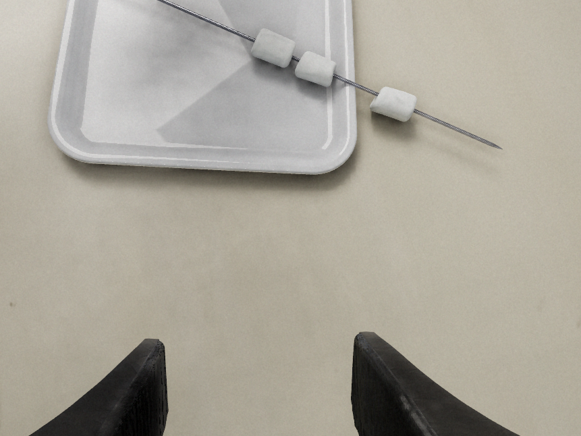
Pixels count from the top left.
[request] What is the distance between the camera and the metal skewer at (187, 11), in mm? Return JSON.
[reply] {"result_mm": 292}
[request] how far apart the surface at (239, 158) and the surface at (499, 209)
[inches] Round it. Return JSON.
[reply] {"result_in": 7}
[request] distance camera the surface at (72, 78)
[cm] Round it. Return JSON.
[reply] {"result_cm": 27}
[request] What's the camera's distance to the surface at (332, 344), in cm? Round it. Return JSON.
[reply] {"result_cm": 26}
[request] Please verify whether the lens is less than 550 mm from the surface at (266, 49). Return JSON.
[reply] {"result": true}
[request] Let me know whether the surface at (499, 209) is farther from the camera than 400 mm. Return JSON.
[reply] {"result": false}
